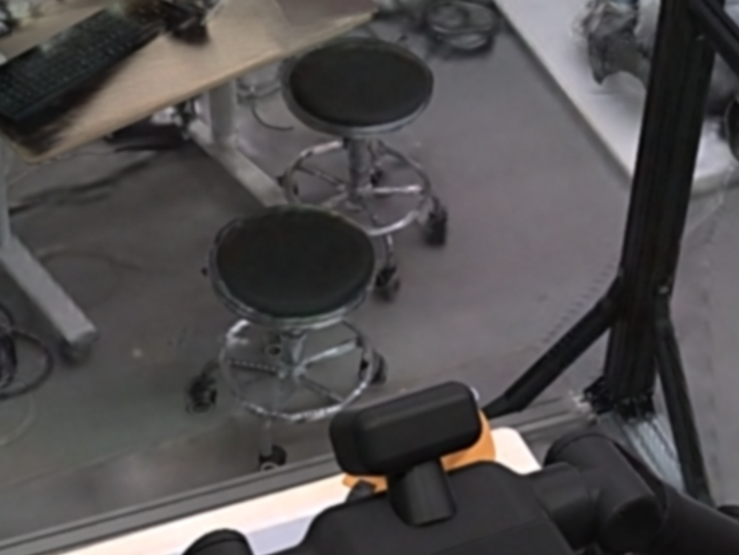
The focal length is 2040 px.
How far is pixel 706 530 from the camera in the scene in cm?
237.3

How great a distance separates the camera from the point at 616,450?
234.6cm

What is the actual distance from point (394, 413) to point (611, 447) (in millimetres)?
301

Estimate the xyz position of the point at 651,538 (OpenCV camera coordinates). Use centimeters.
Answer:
(31.5, 29.1, 229.1)

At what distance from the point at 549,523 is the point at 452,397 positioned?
0.202 metres

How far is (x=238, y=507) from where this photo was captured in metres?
3.166

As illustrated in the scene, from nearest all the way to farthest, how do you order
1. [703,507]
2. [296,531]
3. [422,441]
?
[422,441] < [703,507] < [296,531]

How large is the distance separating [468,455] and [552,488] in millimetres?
639

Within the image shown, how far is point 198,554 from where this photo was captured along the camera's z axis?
2192 mm

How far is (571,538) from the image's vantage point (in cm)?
226.5

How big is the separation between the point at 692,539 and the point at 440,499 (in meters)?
0.343

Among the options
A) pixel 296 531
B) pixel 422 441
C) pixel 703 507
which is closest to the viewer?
pixel 422 441

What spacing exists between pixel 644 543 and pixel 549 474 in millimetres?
133

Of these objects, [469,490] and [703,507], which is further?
[703,507]

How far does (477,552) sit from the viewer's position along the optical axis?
2039mm

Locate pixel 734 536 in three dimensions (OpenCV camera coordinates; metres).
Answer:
(0.428, 0.305, 2.410)

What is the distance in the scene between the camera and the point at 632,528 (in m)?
2.278

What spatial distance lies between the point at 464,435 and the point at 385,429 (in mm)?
92

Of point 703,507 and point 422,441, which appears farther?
point 703,507

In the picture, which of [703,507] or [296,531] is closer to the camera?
[703,507]

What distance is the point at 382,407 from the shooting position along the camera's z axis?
7.167 ft

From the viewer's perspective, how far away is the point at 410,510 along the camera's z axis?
2193 millimetres

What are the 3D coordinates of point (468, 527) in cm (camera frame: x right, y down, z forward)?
(10.6, 26.8, 219.0)
